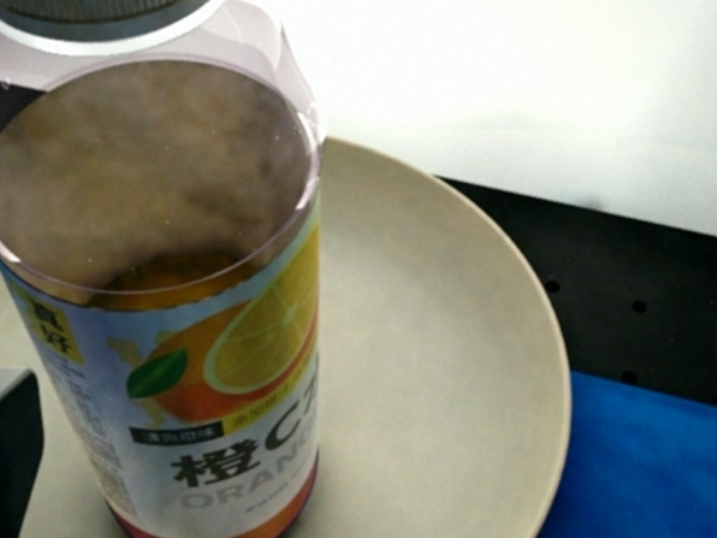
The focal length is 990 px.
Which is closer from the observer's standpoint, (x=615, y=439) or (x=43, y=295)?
(x=43, y=295)

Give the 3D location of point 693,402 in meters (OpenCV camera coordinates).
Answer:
(0.106, 0.042, 0.317)

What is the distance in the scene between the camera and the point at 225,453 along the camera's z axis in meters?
0.220

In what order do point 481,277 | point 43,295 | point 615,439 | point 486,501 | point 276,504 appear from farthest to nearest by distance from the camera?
point 481,277
point 615,439
point 486,501
point 276,504
point 43,295

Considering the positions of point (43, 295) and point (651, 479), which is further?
point (651, 479)

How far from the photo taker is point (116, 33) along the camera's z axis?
139 millimetres

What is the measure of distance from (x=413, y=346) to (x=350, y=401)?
0.029 meters

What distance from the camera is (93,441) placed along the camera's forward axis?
223 millimetres

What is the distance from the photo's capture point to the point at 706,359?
1.081 feet

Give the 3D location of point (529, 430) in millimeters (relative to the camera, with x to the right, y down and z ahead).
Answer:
(51, 48, 294)

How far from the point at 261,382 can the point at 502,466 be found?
11.3 centimetres

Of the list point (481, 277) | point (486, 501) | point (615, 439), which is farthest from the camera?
point (481, 277)

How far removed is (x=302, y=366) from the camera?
22.1cm

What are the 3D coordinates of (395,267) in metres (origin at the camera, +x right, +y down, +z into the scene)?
(0.013, 0.000, 0.345)

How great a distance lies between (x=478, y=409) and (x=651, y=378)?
6.1 centimetres

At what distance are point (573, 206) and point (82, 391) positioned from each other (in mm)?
222

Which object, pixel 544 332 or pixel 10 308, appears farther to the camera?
pixel 10 308

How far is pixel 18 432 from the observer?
4.02 inches

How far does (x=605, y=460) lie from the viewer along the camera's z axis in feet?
0.999

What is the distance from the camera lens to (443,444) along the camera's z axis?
30.4cm

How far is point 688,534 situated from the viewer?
29.0 cm

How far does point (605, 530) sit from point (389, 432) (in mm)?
69

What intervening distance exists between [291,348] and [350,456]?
0.337ft
